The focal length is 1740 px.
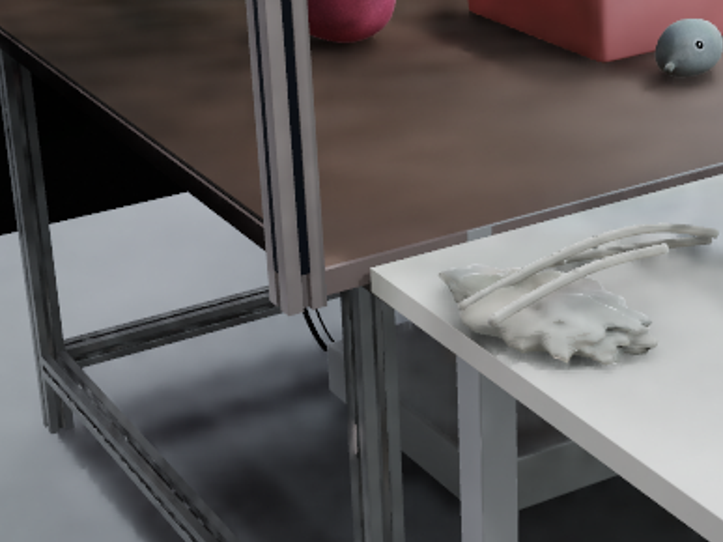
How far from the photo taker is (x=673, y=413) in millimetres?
1323

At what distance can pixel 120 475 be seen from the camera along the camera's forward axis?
268.3 cm

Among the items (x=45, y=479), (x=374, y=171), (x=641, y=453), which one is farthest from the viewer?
(x=45, y=479)

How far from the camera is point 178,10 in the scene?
2.412m

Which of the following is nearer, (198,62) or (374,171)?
(374,171)

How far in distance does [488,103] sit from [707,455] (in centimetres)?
79.5

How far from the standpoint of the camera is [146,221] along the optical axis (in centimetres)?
362.3

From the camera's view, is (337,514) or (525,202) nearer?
(525,202)

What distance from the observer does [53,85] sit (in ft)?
7.181

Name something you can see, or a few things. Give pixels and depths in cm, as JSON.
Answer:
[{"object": "crumpled whitish bag", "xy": [574, 314], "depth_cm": 142.7}, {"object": "small light blue doll", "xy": [692, 57], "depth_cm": 199.8}]

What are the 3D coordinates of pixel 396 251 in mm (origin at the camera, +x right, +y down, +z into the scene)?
(33, -18, 1611)

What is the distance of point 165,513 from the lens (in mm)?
2366

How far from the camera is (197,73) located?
7.016ft

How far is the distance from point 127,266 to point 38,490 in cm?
83.4

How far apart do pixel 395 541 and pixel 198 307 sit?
1.170 m

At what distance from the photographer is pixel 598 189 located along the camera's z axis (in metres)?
1.727

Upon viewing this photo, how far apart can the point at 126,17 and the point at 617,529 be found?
0.994 m

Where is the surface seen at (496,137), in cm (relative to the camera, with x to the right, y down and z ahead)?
(14.5, -14.4, 188.0)
